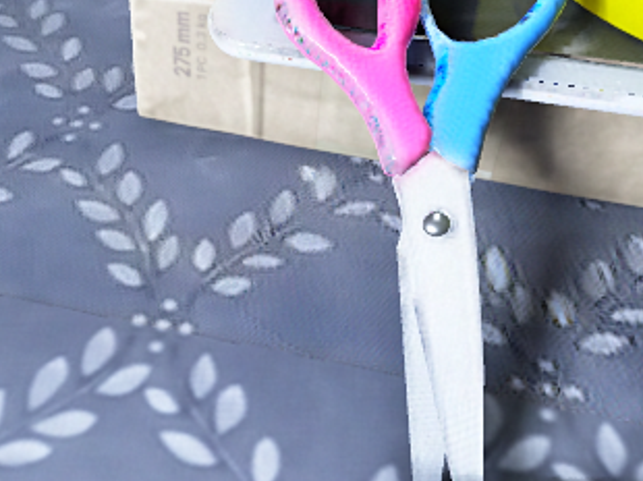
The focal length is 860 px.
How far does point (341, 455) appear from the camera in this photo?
0.581 feet

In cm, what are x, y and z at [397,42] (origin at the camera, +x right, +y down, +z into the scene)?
(1.4, -3.9, 17.6)

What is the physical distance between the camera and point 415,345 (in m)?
0.171

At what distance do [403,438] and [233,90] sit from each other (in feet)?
0.332

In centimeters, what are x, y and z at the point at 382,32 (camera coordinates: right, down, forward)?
(1.1, -4.2, 17.8)

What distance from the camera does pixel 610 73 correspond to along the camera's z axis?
7.33 inches

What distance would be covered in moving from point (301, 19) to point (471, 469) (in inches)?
3.72

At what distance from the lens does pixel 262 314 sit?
200 millimetres

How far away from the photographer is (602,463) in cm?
18.1

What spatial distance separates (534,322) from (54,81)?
150 mm

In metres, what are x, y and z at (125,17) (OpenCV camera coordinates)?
(-0.063, -0.071, 0.271)

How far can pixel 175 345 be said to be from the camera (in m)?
0.192

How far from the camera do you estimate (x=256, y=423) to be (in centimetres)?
18.0

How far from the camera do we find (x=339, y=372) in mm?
191

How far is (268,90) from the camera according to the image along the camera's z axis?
22.4 centimetres
